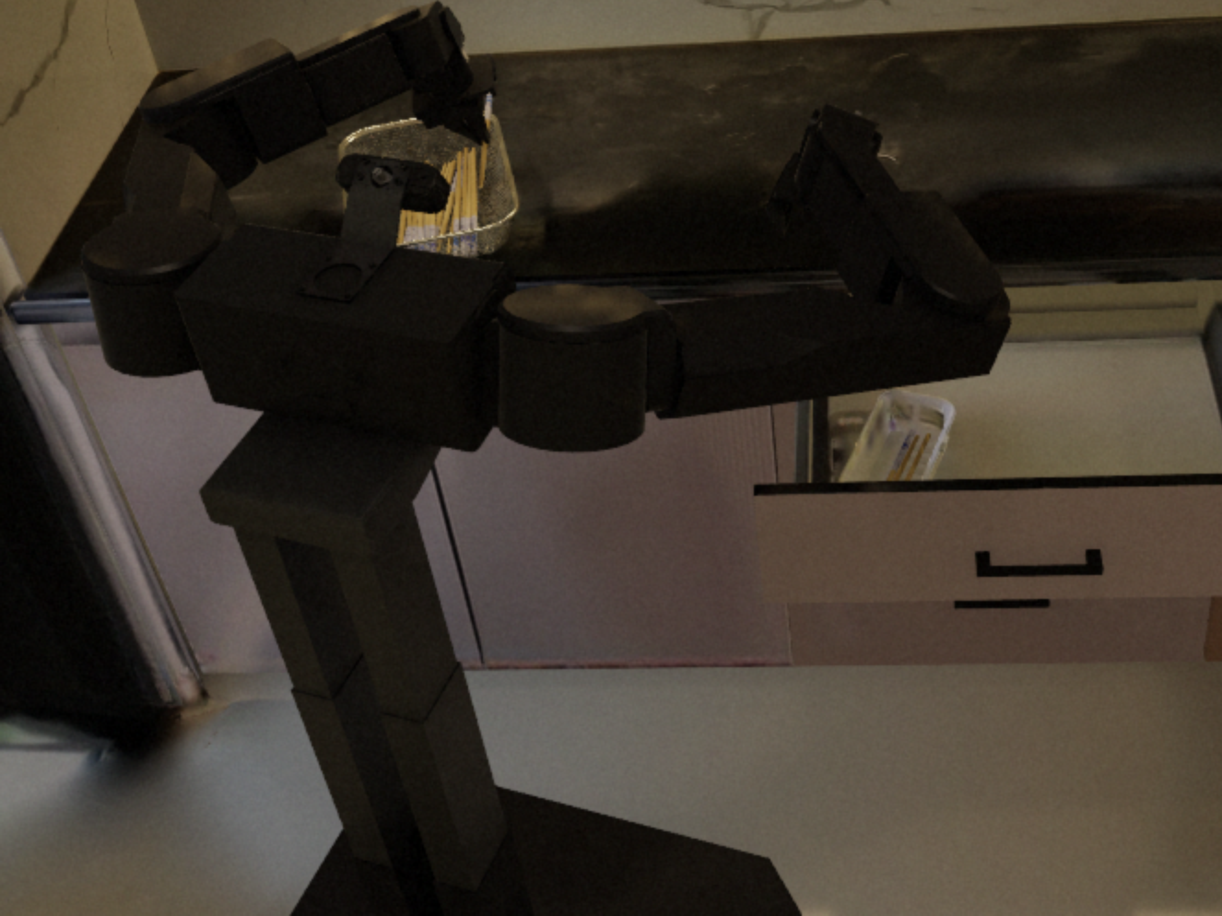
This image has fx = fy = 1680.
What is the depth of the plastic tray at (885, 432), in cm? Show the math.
True size: about 10.0 cm
Edges: (864, 426), (939, 462)
Apparent size = sqrt((939 - 864)^2 + (462 - 426)^2) = 83 px
Depth = focal length * true size / apparent size = 1680 * 10.0 / 83 = 202.4 cm
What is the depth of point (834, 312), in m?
1.436
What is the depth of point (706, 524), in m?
2.346
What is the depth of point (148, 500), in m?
2.378
